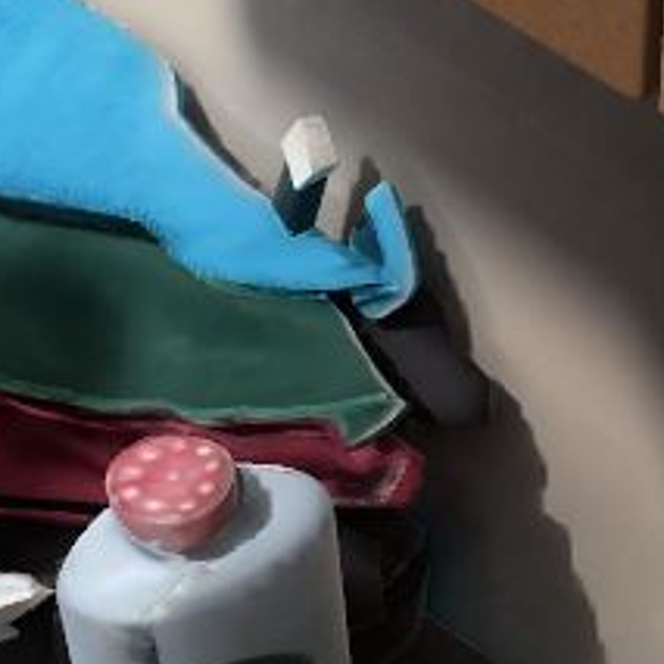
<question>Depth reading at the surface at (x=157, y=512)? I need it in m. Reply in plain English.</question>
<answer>It's roughly 1.64 m from the lens.</answer>
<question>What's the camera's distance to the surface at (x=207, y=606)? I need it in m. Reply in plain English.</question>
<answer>Its depth is about 1.65 m.</answer>
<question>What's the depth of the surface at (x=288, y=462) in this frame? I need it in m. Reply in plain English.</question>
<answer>Roughly 1.77 m.</answer>
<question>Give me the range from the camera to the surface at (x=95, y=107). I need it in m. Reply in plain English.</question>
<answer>Maybe 1.85 m.</answer>
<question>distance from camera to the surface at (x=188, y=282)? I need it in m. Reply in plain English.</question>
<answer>That's 1.81 m.</answer>
